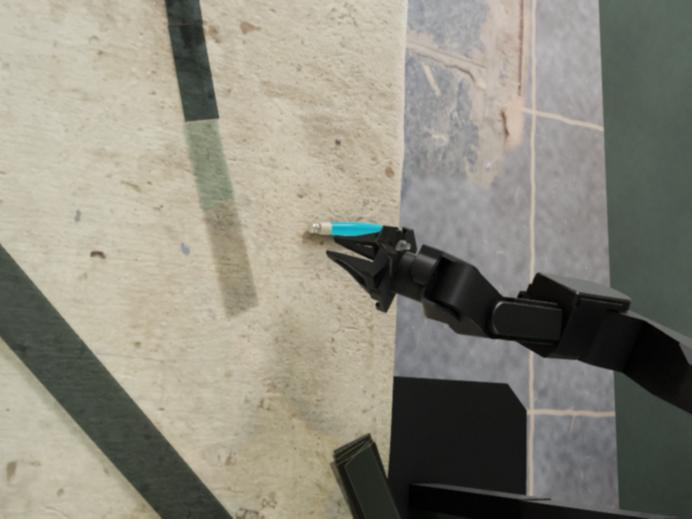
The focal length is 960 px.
Question: What's the camera depth reading for point <623, 446> (feet)?
Answer: 9.1 ft

Question: What's the camera depth reading for point <558, 109> (feet)?
Answer: 9.3 ft

Question: What's the camera depth reading for point <396, 371> (feet)?
Answer: 7.9 ft

